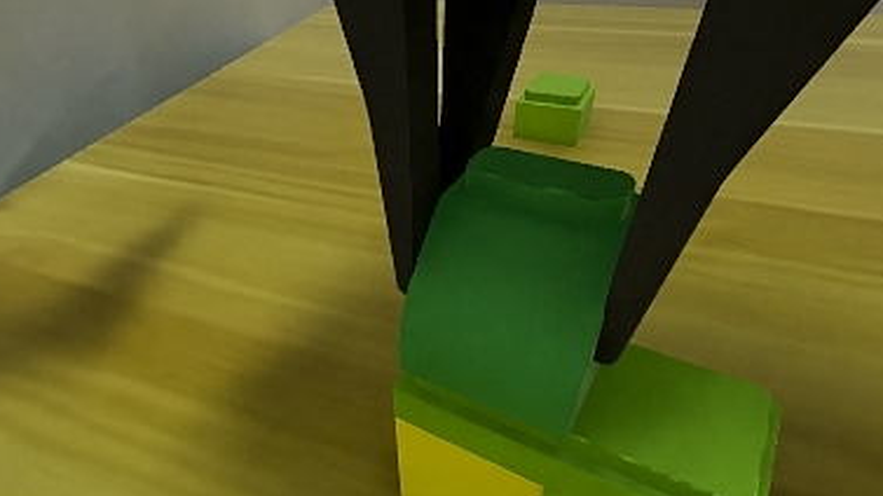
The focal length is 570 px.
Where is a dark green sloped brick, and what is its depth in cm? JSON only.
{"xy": [511, 239], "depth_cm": 9.2}
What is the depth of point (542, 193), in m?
0.09
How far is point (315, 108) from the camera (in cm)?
34.1
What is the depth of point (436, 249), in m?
0.10
